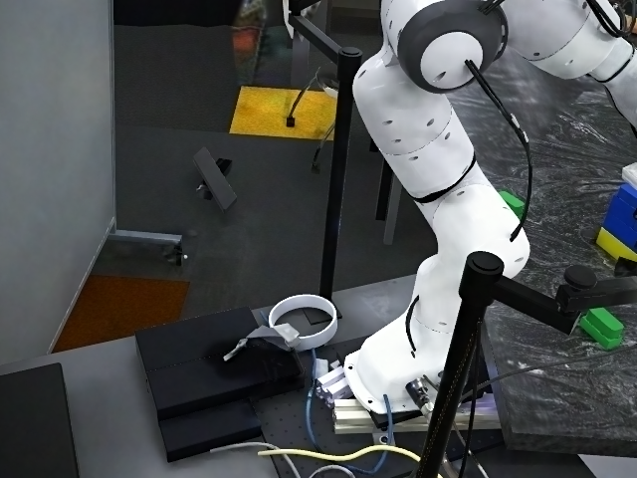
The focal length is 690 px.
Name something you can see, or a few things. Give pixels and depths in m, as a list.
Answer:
- black case (228, 373): 1.196 m

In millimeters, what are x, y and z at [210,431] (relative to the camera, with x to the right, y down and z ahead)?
(-176, 314, 1131)

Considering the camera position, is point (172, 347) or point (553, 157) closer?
point (172, 347)

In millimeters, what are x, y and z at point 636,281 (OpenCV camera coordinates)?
(313, 42, 683)

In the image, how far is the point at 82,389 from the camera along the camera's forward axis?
48.03 inches

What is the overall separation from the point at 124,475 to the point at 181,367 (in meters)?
0.196

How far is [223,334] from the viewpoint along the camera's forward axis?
4.183ft

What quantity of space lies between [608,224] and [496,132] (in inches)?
18.63

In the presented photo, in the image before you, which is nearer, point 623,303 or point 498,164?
point 623,303

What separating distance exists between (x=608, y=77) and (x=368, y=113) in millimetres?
373

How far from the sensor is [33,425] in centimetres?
105.4

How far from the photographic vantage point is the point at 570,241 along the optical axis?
137.8 cm

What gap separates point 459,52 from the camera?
0.731 meters

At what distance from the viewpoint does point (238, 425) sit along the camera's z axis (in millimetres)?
1145

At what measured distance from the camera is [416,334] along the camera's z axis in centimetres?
113.6

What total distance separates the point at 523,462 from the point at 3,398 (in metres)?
0.850

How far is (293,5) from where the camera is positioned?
4.081 ft

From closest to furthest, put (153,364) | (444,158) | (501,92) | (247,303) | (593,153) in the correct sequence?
(444,158), (153,364), (593,153), (501,92), (247,303)
